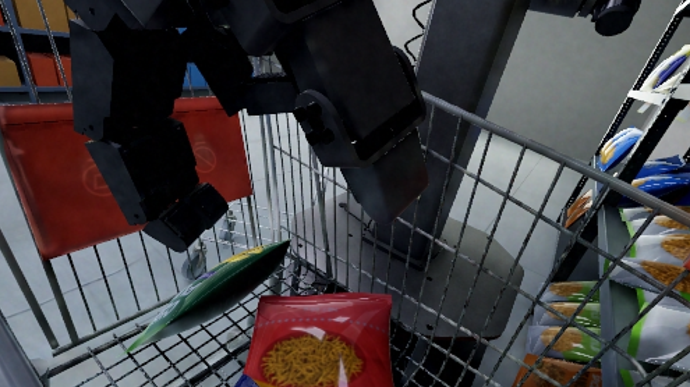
What's the distance from my viewpoint to the metal shelf rack located at (665,107)? Answer: 36.4 inches
Is the distance from the camera to the green corn snack packet located at (213,286) smaller than the distance from the camera to the point at (98,276)? Reply YES or NO. Answer: YES
How far from the camera would you say the point at (409,130) is? Answer: 3.7 inches
